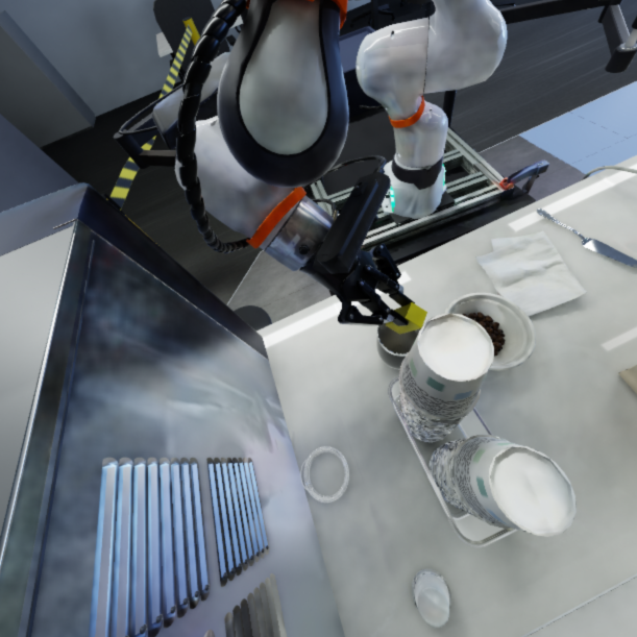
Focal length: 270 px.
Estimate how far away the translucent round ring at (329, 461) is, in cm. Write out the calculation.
Real span ≈ 8.1 cm
Opposite edges: (308, 492), (343, 457)
Apparent span = √((343 − 308)² + (492 − 457)²) = 49 px
Depth = focal length × real span / apparent span = 270 × 8.1 / 49 = 44.6 cm
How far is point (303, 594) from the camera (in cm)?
33.1
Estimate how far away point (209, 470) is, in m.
0.274
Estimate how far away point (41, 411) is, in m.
0.157
